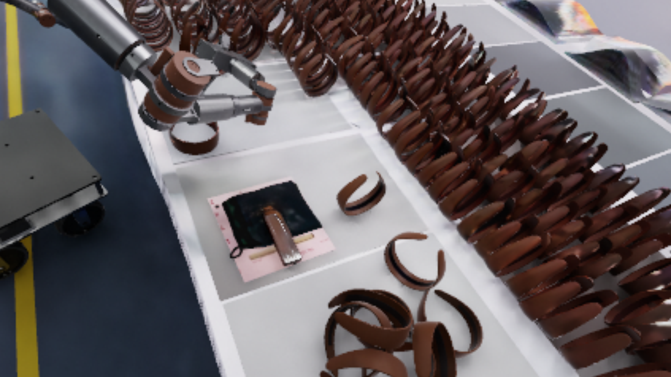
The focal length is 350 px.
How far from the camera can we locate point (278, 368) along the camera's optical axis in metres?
0.623

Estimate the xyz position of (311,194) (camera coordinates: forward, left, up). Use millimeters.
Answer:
(903, 70, -15)

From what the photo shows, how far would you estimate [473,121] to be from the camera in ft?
3.579

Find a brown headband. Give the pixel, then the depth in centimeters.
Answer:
[359, 206], 90.8 centimeters

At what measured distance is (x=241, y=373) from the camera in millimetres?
601

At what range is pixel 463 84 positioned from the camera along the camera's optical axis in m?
1.224

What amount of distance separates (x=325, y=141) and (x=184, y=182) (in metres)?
0.427

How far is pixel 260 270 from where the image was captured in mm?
729

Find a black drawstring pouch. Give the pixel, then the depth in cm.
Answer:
[302,222], 83.2 cm

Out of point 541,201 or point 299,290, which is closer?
point 299,290

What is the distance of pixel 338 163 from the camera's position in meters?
0.999

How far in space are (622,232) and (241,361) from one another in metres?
0.931

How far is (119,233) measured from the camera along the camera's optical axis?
141.6 cm

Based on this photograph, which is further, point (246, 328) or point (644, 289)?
point (644, 289)

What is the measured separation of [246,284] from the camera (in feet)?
2.306

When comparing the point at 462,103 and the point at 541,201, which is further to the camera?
the point at 462,103

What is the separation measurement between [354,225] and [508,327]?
401 millimetres

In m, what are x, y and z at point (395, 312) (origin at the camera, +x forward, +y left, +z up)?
(0.678, -0.108, -0.238)

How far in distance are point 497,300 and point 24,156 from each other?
1551 millimetres
